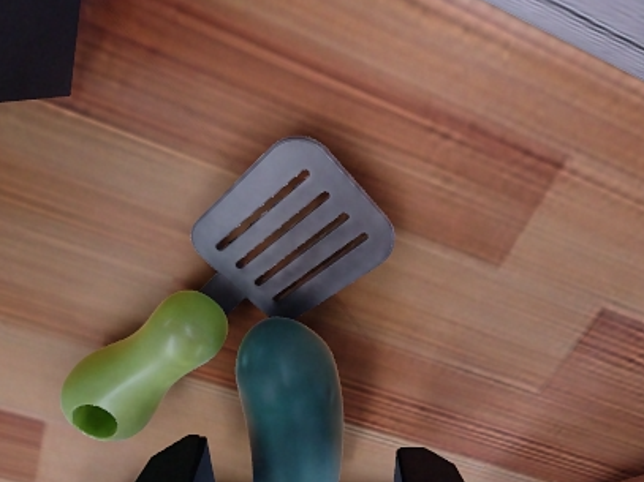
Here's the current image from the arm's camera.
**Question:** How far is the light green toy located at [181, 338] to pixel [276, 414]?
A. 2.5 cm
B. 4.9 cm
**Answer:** A

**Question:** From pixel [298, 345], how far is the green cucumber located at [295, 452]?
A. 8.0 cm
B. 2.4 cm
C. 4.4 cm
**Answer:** B

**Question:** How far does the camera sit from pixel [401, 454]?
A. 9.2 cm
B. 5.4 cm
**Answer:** A

